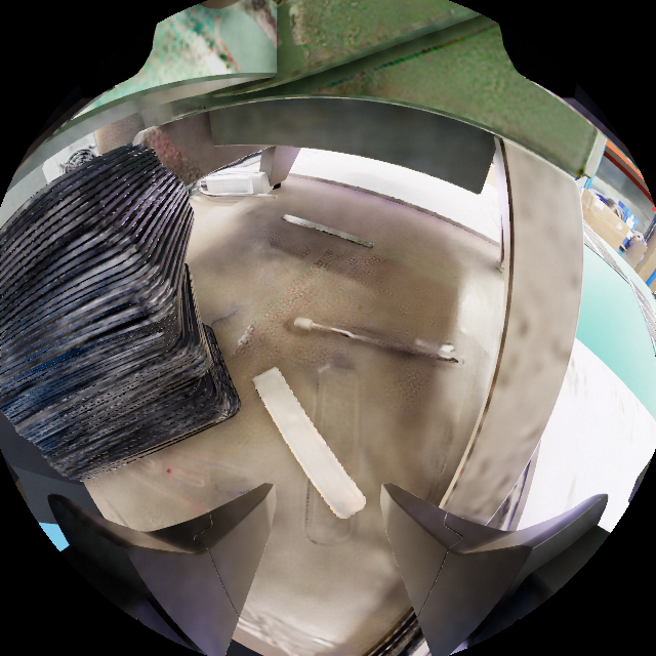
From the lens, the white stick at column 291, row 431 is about twelve centimetres away.
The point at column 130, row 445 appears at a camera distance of nine centimetres.
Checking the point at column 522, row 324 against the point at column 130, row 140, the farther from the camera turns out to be the point at column 130, row 140.
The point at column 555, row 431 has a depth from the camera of seven centimetres.
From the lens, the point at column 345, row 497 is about ten centimetres away.
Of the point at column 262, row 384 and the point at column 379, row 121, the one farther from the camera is the point at column 262, row 384.
